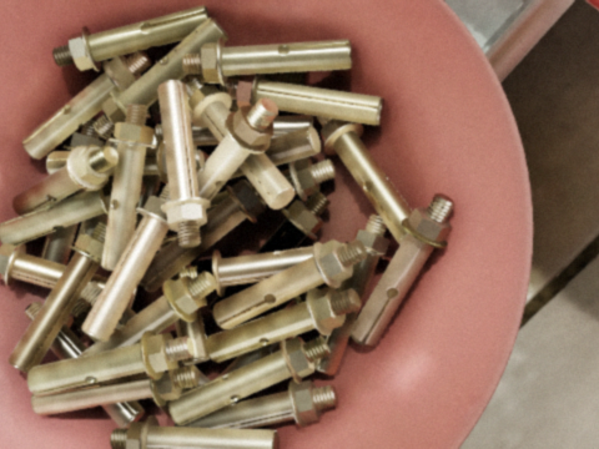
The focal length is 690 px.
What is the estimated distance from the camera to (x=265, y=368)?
0.236 meters

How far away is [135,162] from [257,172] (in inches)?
1.75

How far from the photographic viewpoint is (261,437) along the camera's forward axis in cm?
23.0

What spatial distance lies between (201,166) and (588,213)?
0.205m

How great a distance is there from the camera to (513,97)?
35.8 centimetres

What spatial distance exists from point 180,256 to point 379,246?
0.232ft

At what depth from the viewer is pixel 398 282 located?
22.8 centimetres

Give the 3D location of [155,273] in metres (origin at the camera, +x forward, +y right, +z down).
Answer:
(0.243, -0.051, 0.017)

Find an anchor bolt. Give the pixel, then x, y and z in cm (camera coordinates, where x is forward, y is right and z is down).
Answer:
[387, 298], at (23.1, 3.0, 2.5)

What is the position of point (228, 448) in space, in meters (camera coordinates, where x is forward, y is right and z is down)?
(0.231, -0.024, 0.075)

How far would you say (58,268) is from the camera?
257 millimetres

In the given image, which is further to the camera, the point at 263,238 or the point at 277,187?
the point at 263,238

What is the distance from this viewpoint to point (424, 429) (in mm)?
212

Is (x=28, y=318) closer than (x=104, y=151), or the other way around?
(x=104, y=151)

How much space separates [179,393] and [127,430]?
0.022m

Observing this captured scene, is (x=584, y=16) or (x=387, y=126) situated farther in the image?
(x=584, y=16)

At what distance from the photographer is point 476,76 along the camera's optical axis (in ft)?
0.716

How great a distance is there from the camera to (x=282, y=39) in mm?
259
